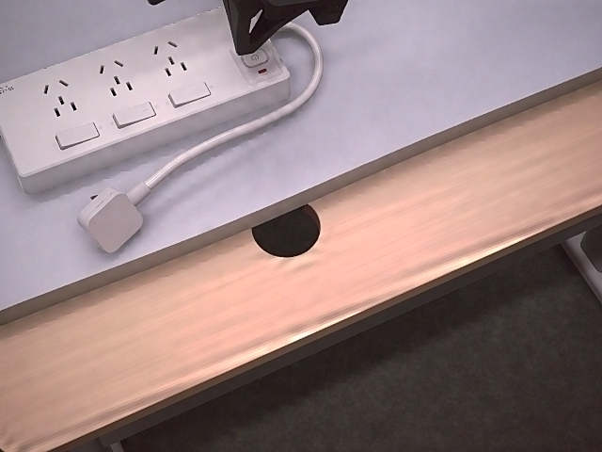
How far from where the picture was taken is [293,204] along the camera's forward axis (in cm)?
77.2

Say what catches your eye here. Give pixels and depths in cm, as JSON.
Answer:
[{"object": "white power strip", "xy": [194, 65], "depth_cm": 78.6}, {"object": "white power cord", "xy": [100, 217], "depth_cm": 71.1}]

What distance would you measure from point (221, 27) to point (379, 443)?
700mm

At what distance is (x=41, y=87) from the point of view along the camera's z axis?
0.773 meters

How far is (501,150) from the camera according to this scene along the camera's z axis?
0.808 meters

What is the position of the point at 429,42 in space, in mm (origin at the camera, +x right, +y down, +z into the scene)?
(104, -149, 833)

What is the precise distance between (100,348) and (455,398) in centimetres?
73.7

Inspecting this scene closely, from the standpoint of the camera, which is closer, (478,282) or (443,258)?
(443,258)

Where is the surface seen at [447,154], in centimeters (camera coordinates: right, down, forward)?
(11.5, -5.6, 80.5)

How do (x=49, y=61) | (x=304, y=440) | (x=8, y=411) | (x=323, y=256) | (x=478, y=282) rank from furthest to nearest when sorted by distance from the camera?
(x=478, y=282), (x=304, y=440), (x=49, y=61), (x=323, y=256), (x=8, y=411)

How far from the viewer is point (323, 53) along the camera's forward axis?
0.826 m

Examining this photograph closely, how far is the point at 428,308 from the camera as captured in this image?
1420mm

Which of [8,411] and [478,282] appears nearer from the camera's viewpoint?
[8,411]

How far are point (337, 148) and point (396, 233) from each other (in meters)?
0.079

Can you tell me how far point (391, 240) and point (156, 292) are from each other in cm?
17.8

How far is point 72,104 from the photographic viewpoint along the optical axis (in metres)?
0.770

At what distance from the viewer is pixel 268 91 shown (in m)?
0.785

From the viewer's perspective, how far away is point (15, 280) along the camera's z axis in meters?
0.722
